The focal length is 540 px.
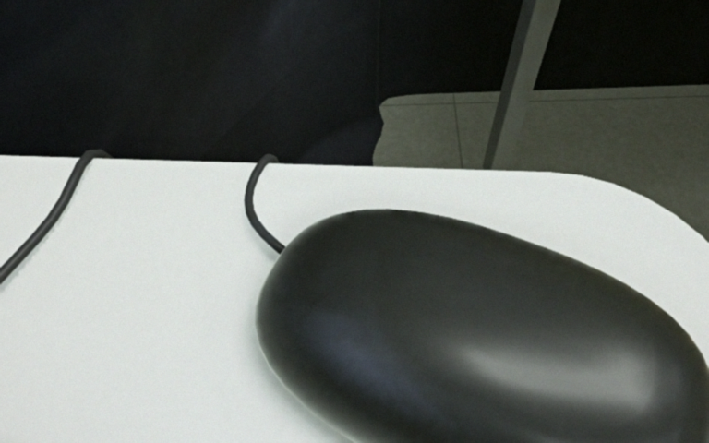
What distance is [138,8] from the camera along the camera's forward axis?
596 millimetres

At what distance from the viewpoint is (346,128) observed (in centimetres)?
120.4

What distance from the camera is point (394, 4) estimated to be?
1.066 metres

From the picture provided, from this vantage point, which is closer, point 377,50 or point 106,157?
point 106,157

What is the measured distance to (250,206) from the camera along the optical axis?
0.567 ft

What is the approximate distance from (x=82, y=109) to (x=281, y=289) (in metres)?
0.527

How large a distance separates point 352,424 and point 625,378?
0.059 meters

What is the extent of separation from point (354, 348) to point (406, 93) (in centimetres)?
120.6

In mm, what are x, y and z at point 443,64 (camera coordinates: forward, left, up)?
(1200, -198, 351)

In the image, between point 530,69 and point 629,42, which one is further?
point 629,42

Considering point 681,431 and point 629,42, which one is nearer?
point 681,431

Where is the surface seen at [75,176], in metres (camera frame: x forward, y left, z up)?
(0.183, 0.095, 0.015)

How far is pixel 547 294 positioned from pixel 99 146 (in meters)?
0.607

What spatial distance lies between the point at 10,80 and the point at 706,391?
560 mm

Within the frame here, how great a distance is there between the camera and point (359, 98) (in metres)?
1.141

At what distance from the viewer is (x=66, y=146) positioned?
0.571 meters

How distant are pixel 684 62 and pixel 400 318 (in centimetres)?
134.5

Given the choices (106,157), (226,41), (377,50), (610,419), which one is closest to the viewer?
(610,419)

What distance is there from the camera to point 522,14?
82.1 cm

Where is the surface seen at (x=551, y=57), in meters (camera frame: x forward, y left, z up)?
(1.183, -0.433, 0.360)

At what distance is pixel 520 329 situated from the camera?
115mm

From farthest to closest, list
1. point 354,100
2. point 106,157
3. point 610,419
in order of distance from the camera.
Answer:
point 354,100
point 106,157
point 610,419

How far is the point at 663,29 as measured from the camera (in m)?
1.121
